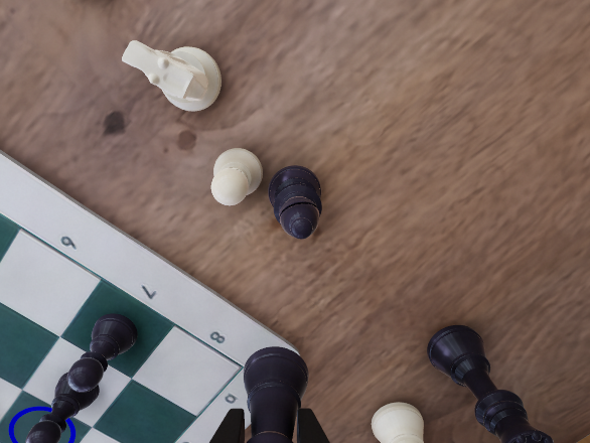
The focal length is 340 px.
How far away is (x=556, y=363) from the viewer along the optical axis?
0.579ft

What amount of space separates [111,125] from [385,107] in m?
0.11

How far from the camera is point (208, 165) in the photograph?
13.5 cm

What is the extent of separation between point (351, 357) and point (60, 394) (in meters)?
0.14

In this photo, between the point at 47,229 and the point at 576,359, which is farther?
the point at 576,359

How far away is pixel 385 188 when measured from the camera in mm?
142

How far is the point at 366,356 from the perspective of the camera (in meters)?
0.17

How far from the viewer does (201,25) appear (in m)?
0.12

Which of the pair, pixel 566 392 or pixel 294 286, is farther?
pixel 566 392

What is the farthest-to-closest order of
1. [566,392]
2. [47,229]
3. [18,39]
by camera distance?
[566,392] → [47,229] → [18,39]

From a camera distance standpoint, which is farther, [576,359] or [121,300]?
[576,359]

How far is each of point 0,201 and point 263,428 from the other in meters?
0.14

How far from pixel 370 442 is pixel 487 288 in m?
0.10

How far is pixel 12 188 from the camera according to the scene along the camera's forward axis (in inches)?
5.15

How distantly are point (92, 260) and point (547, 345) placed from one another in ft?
0.71

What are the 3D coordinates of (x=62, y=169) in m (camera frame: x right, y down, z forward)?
(-0.096, -0.022, 0.132)

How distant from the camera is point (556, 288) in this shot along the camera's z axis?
6.38 inches

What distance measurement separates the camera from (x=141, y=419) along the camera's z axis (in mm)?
173

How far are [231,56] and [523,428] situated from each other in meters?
0.17

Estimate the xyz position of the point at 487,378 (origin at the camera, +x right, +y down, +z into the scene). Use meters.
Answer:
(0.078, 0.063, 0.147)

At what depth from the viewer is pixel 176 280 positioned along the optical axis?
0.15m

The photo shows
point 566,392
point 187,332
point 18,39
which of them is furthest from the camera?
point 566,392

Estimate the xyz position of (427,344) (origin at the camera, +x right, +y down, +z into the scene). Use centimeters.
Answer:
(6.3, 5.8, 16.9)
